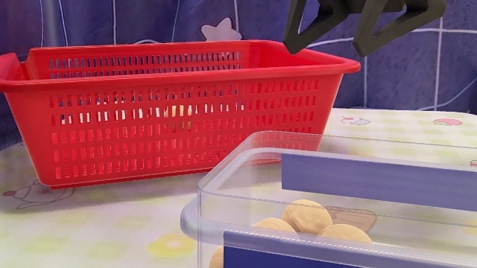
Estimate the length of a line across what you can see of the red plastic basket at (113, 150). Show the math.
Actual span: about 29.5 cm
Edges: (15, 119), (331, 108)
Apparent span = sqrt((331 - 15)^2 + (119 - 108)^2) = 316 px
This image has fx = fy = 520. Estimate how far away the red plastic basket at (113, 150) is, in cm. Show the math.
Depth = focal length * actual span / apparent span = 520 * 29.5 / 316 = 48.5 cm
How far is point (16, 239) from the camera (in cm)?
38.7
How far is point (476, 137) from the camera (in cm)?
65.0
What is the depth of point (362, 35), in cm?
34.4
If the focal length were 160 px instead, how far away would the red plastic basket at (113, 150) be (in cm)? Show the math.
Depth = focal length * actual span / apparent span = 160 * 29.5 / 316 = 14.9 cm
